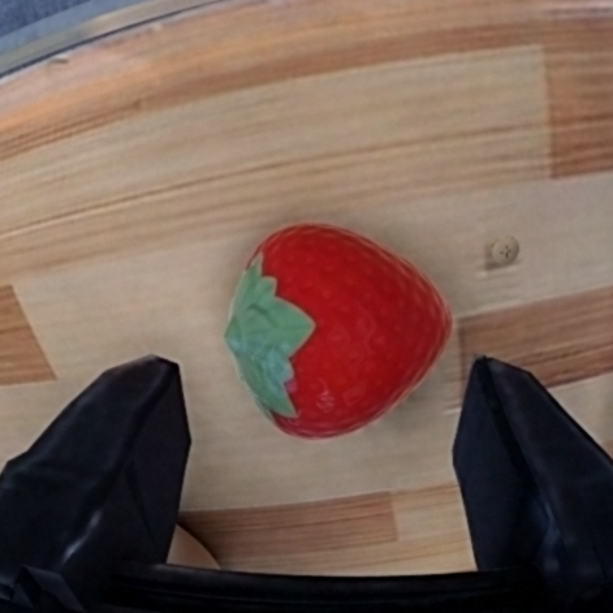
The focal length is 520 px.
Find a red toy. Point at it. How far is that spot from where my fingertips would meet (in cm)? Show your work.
Where the fingertips would meet: at (319, 402), depth ≈ 9.0 cm
Red toy: at (314, 294), depth ≈ 8.1 cm
Forward = object depth − fingertip depth = 8.1 − 9.0 = -0.9 cm
Right of the fingertips ≈ -0.1 cm
Down from the fingertips ≈ -2.0 cm
Total distance = √(forward² + right² + down²) = √((-0.9)² + (-0.1)² + (-2.0)²) = 2.2 cm
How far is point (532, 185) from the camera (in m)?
0.11
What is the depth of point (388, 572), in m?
0.17
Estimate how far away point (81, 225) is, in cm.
11.1
